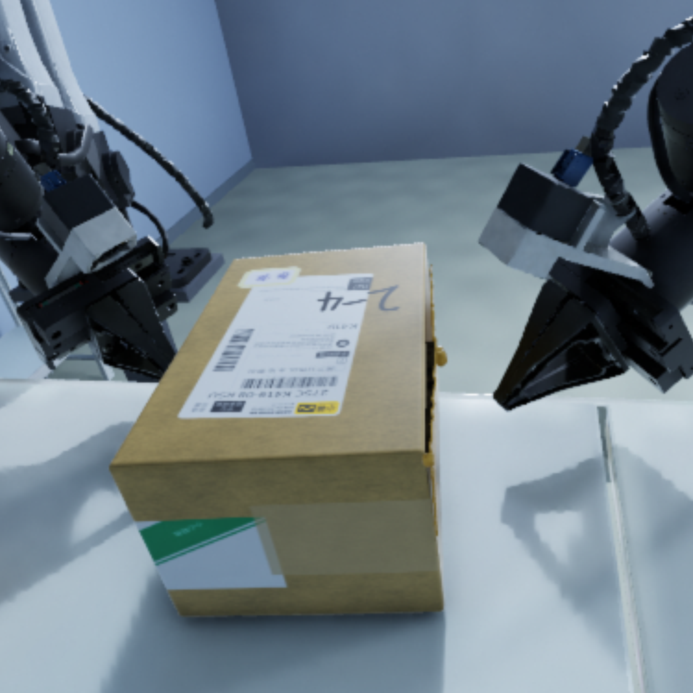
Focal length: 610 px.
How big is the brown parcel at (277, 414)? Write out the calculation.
Real size ≈ 21.0 cm
Endpoints: (275, 255), (281, 615)
Size in the image = √((281 − 275)² + (615 − 255)²) = 360 px
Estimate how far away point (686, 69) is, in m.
0.288
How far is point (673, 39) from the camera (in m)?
0.244
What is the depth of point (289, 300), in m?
0.356
